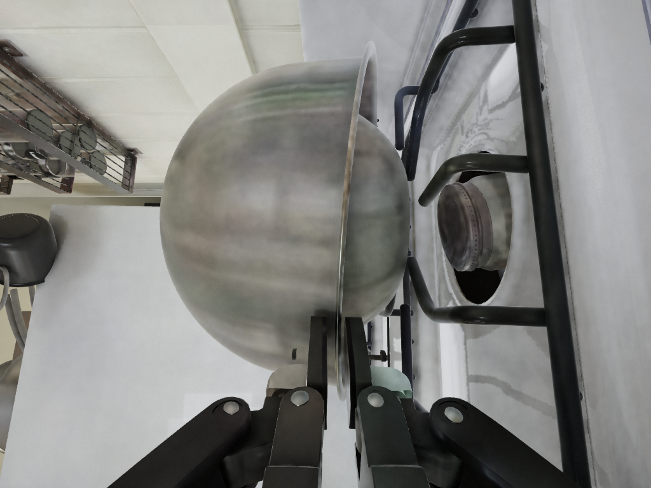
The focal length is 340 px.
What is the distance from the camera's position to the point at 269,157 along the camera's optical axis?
139 mm

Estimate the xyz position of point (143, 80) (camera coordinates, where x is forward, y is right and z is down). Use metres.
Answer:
(0.472, -0.254, -0.228)

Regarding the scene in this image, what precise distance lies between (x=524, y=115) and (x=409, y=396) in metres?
0.110

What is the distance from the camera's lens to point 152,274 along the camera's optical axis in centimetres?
77.2

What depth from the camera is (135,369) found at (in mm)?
730

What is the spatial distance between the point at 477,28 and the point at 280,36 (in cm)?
32.2

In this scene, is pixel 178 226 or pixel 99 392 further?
pixel 99 392

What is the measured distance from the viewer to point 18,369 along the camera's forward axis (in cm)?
79.2

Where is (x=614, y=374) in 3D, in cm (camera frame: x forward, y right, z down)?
(8.8, 7.5, 3.4)

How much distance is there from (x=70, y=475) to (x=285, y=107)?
90.6cm

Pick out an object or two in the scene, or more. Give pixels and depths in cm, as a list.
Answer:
- jar [42, 127]: 47.8 cm

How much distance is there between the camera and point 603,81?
101 millimetres

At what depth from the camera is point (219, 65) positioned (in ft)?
1.376

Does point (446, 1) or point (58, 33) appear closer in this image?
point (446, 1)

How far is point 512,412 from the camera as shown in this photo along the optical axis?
0.179 m

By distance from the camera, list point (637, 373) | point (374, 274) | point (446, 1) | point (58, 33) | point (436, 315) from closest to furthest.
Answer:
point (637, 373), point (436, 315), point (374, 274), point (446, 1), point (58, 33)

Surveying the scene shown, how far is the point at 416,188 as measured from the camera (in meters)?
0.348

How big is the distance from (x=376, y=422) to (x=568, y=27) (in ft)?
0.439
